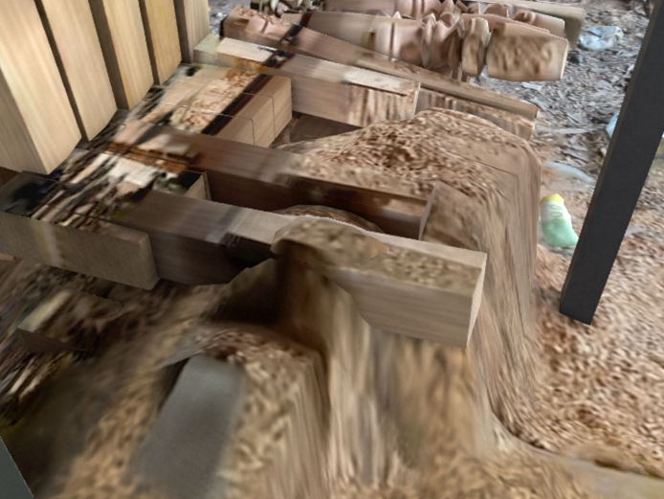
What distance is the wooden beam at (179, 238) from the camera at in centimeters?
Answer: That's 55.6 centimeters.
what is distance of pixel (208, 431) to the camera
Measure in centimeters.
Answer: 45.5 centimeters.
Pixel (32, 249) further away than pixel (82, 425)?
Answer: yes
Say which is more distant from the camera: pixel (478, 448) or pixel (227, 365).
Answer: Pixel (478, 448) sits farther back.
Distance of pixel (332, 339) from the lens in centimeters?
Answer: Roughly 53.7 centimeters.
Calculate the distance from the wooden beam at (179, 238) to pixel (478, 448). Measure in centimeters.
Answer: Straight line: 33.5 centimeters.
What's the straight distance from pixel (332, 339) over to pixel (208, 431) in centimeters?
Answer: It's about 13.2 centimeters.
